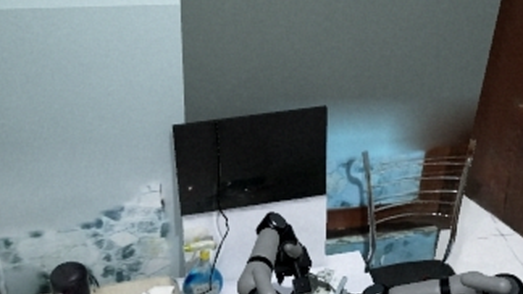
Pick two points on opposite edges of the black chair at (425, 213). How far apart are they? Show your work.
Actual span ≈ 29.5 cm
Edges: (368, 215), (459, 213)
Span in pixels = √((459 - 368)² + (215 - 213)²) = 91 px
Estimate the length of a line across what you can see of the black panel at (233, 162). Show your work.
Actual span ≈ 43.6 cm
Edges: (176, 170), (325, 151)
Span in pixels = √((325 - 176)² + (170 - 151)²) = 150 px
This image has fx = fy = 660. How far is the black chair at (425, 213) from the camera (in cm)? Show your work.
Depth = focal length × actual span / span in pixels = 660 × 29.5 / 91 = 214.0 cm
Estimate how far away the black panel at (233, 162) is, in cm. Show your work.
Depth = focal length × actual span / span in pixels = 660 × 43.6 / 150 = 191.8 cm
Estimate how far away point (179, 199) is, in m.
1.873
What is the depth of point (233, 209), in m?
1.955
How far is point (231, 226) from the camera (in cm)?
197.4
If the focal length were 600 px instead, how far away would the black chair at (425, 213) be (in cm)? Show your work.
Depth = focal length × actual span / span in pixels = 600 × 29.5 / 91 = 194.5 cm
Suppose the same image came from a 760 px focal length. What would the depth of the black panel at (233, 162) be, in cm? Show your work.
Depth = focal length × actual span / span in pixels = 760 × 43.6 / 150 = 220.9 cm
